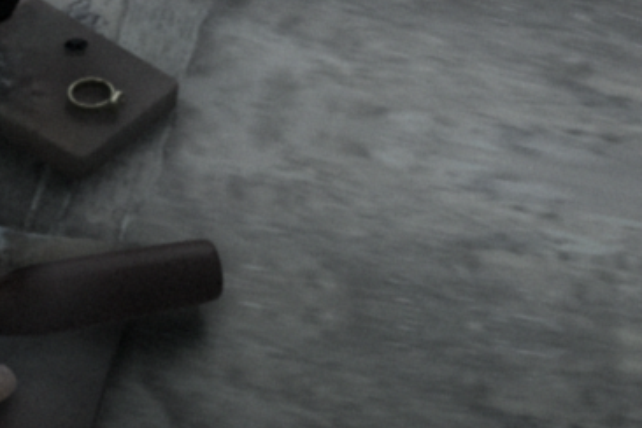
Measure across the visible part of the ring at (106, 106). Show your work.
Real size ≈ 2.1 cm
Opposite edges: (67, 95), (124, 95)
Size in the image = 124 − 67 = 57 px
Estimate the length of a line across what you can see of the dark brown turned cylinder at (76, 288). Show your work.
Real size ≈ 2.4 cm
Opposite edges: (70, 257), (85, 327)
Size in the image = √((85 − 70)² + (327 − 257)²) = 72 px
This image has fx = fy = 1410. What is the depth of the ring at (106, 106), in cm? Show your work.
Depth = focal length × real size ÷ size in the image = 1410 × 2.1 ÷ 57 = 51.9 cm
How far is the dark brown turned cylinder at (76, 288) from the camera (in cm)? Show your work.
Depth = focal length × real size ÷ size in the image = 1410 × 2.4 ÷ 72 = 47.0 cm
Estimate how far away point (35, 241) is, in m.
0.495
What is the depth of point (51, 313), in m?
0.454
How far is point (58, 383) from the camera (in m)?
0.455
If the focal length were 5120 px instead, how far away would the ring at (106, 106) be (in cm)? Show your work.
Depth = focal length × real size ÷ size in the image = 5120 × 2.1 ÷ 57 = 188.6 cm
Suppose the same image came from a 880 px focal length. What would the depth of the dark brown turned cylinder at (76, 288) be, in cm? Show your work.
Depth = focal length × real size ÷ size in the image = 880 × 2.4 ÷ 72 = 29.3 cm
